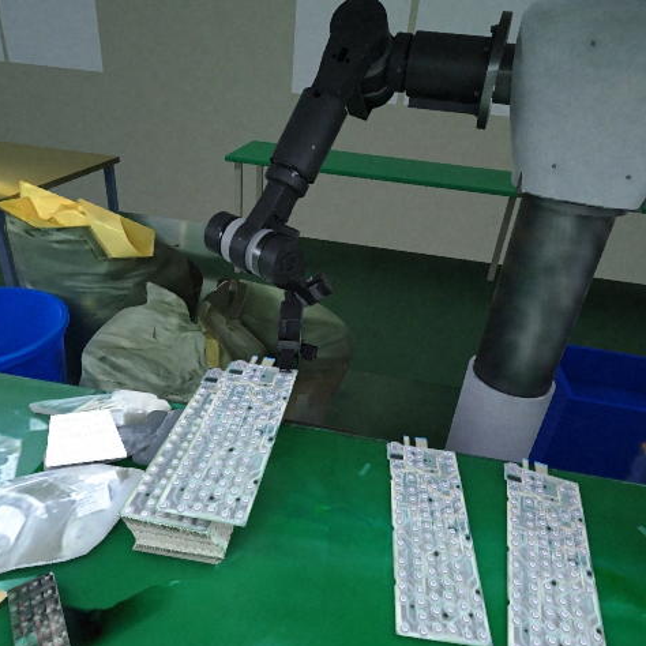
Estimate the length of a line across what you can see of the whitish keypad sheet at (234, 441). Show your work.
Physical span ≈ 12.0 cm
Edges: (198, 429), (269, 453)
Span in the image = √((269 − 198)² + (453 − 429)²) = 75 px
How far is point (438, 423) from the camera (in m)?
2.19
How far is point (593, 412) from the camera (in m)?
1.64
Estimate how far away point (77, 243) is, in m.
1.62
